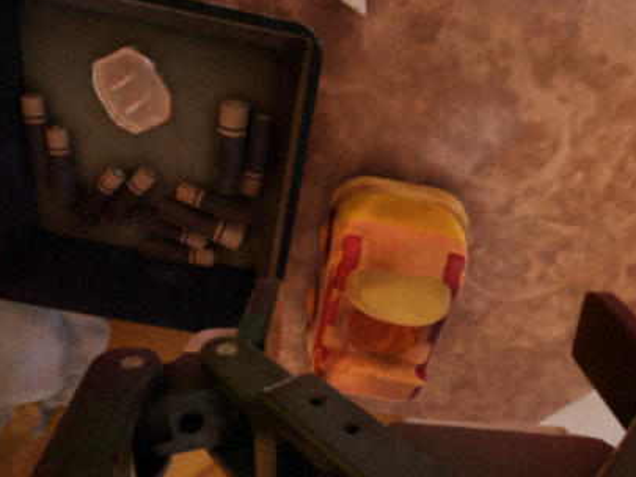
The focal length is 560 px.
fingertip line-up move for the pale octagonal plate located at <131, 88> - 13.6cm left, then 4.9cm up
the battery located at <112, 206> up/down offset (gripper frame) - 1.5cm down
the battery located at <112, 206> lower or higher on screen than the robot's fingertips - higher
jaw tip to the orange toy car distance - 11.5cm
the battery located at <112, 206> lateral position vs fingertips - 15.7cm left
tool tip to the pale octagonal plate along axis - 14.6cm
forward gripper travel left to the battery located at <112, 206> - 14.8cm
